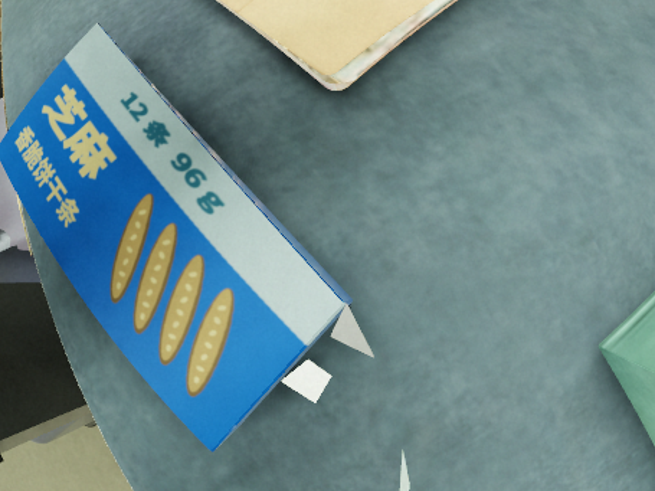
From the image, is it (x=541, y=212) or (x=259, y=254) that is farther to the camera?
(x=541, y=212)

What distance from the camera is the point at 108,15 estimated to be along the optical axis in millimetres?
246

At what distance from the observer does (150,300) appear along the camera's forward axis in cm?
17.2

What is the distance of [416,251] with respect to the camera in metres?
0.200

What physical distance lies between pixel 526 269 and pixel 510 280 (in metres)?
0.010

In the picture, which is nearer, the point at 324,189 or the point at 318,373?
the point at 318,373

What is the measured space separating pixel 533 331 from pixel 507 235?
5.2 cm

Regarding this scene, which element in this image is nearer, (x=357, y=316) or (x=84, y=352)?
(x=357, y=316)

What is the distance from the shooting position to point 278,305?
0.536 feet

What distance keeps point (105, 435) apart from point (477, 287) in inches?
9.39

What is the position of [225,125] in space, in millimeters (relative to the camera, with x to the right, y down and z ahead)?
(-58, -68, 221)

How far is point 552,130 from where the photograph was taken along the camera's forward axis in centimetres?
19.6

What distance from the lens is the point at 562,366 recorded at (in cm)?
18.3

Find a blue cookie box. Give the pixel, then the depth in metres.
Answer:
(235, 307), 0.166 metres

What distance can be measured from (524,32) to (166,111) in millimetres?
200

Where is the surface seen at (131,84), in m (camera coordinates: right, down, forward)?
(-0.098, -0.082, 0.180)

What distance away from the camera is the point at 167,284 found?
170 mm

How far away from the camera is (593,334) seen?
0.182 metres
